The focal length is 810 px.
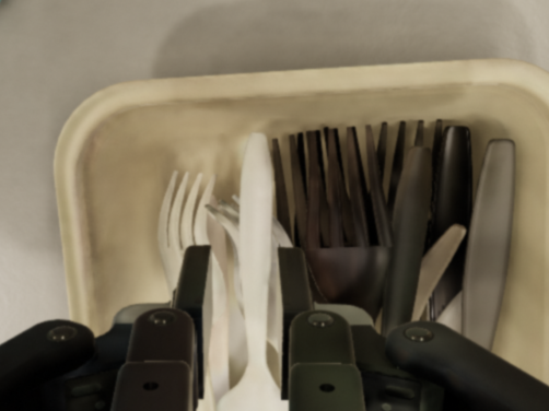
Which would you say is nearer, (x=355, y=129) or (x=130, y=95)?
(x=130, y=95)

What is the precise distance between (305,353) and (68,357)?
0.141ft

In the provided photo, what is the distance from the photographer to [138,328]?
15.4 cm

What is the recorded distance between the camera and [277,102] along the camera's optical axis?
232 mm

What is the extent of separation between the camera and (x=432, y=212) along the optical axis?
0.269 m

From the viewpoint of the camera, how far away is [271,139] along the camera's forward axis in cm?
27.6

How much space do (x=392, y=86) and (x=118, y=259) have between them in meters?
0.100

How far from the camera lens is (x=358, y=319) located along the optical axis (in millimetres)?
170

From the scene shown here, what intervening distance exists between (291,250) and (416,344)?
5.4cm

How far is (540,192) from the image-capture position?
0.242 m

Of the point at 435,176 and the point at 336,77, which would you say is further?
the point at 435,176

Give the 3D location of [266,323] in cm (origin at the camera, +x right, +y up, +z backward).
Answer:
(-0.3, -3.8, -26.4)

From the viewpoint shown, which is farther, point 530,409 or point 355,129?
point 355,129

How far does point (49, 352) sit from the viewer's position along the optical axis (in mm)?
145

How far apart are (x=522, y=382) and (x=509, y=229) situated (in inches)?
4.80

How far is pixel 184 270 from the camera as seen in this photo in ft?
0.606

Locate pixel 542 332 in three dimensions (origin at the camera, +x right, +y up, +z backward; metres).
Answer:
(0.083, -0.039, -0.251)
